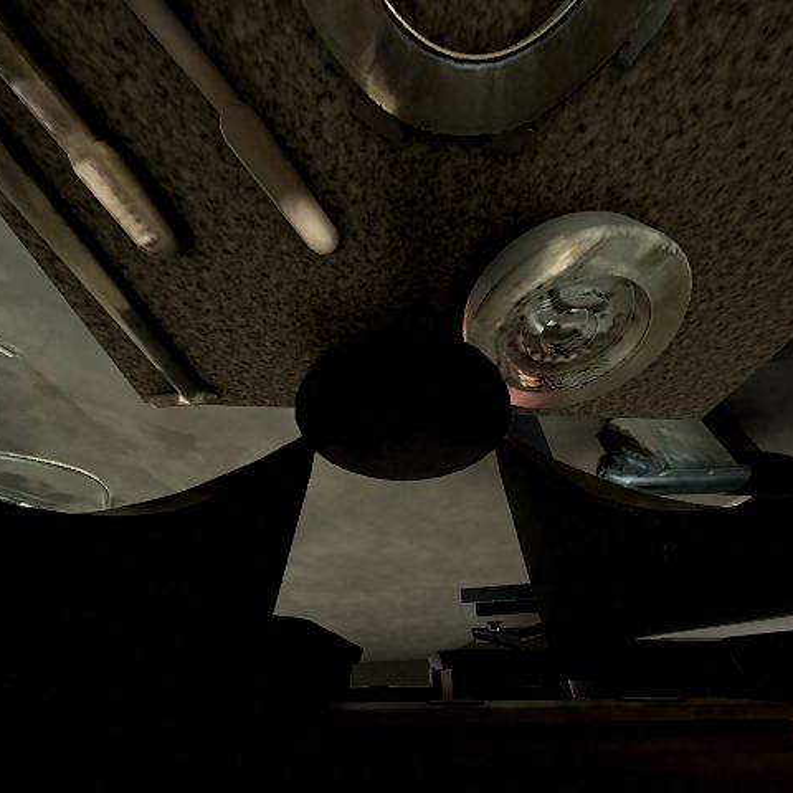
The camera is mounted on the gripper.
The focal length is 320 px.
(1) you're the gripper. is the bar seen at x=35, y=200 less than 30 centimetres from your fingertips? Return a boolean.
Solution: true
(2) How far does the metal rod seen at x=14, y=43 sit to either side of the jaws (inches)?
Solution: 4.3 inches to the left or so.
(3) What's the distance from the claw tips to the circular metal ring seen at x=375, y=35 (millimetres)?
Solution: The fingertips are 131 millimetres from the circular metal ring seen at x=375, y=35.
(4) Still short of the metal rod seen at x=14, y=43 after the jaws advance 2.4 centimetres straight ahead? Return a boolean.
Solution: true
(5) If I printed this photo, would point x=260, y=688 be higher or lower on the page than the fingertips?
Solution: Point x=260, y=688 is lower in the photo.
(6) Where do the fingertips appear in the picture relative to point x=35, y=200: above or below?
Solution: In the picture, the fingertips are below point x=35, y=200.
